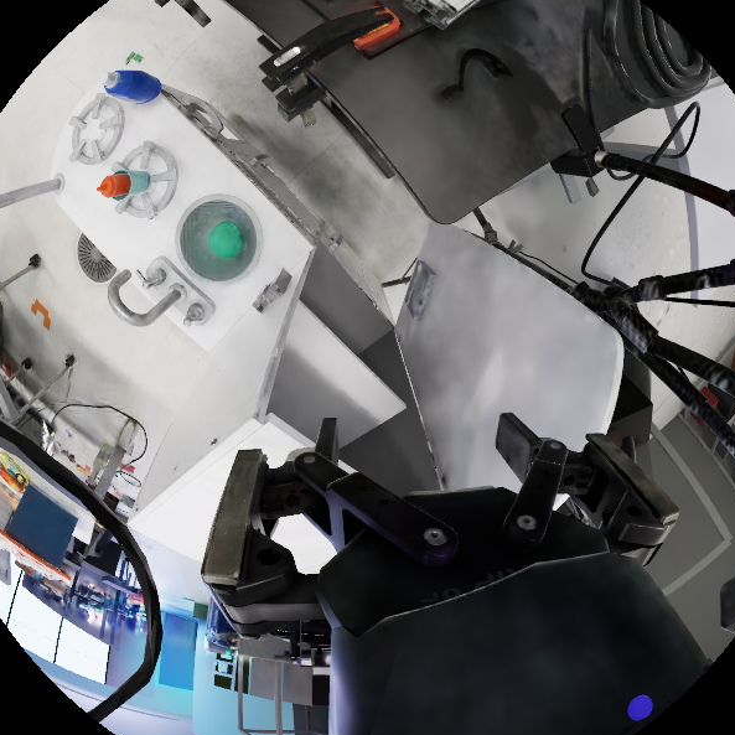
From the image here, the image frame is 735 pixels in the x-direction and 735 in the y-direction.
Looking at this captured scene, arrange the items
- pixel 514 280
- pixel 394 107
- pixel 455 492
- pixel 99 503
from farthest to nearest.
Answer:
pixel 514 280 > pixel 394 107 > pixel 455 492 > pixel 99 503

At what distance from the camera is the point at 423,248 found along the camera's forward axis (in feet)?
1.82

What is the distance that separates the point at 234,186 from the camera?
0.41 meters

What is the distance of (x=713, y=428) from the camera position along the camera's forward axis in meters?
0.14

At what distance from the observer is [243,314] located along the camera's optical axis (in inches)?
21.07

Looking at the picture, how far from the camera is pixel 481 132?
190 mm

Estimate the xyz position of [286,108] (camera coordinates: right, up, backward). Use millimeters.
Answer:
(-70, 220, -194)

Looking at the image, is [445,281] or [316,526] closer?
[316,526]

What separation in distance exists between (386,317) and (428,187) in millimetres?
442

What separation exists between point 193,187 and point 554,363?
548 millimetres

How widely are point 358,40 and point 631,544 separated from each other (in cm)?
30.6

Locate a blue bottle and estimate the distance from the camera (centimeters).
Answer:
[145, 97], 25.7 centimeters

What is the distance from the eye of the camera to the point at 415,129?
189mm

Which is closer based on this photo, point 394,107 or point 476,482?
point 394,107

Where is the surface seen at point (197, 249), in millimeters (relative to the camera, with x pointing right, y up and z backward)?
(-314, 216, -486)

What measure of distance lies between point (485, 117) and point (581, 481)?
0.866 feet

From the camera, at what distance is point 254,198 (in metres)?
0.42

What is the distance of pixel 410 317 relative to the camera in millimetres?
570
